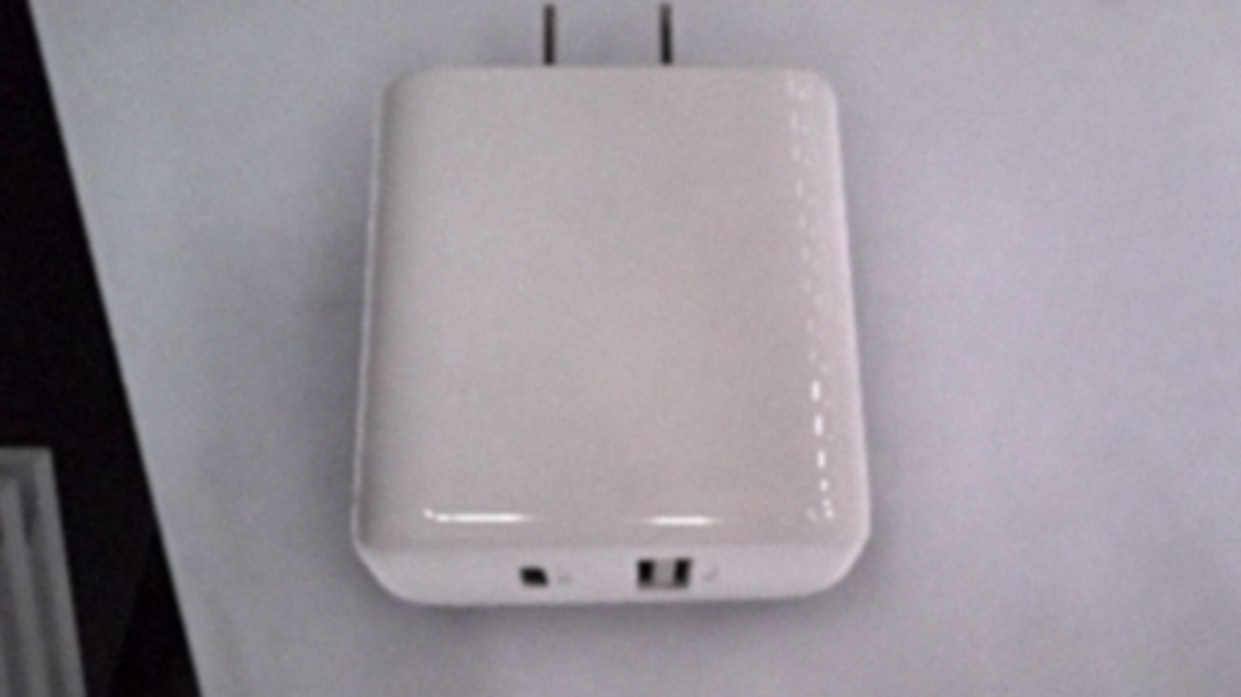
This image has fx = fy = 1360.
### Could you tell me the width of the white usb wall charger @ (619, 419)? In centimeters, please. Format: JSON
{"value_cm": 4.5}

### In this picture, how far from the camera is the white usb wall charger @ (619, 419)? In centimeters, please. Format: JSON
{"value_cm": 12.1}

